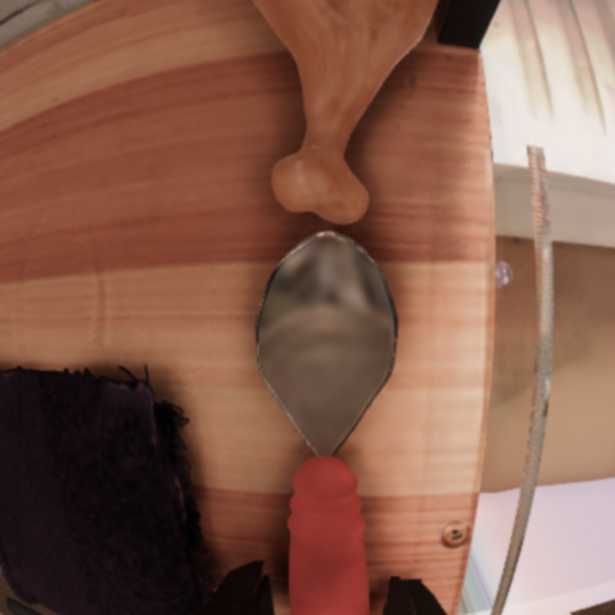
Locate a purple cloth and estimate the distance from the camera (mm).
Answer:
(58, 463), 90 mm

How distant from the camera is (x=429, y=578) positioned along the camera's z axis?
86 mm

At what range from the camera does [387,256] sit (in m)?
0.085

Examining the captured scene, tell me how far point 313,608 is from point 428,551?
0.117 ft

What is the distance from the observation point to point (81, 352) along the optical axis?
0.097 m

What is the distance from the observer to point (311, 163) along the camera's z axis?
7.1cm

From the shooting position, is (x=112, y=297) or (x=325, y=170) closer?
(x=325, y=170)

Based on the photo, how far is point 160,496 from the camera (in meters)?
0.084

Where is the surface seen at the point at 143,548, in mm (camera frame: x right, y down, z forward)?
(-48, 65, 83)

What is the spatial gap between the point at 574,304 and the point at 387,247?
0.157 meters

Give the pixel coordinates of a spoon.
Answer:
(314,316)

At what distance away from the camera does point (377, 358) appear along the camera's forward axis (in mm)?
84

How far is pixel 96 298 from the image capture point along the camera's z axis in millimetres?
96

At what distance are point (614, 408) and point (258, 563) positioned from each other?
216 mm

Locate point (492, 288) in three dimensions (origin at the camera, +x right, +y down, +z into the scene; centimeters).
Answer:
(4.4, -0.5, 8.2)

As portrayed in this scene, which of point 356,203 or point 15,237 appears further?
point 15,237

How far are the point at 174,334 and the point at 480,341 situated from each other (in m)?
0.076

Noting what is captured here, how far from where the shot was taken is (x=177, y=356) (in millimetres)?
93
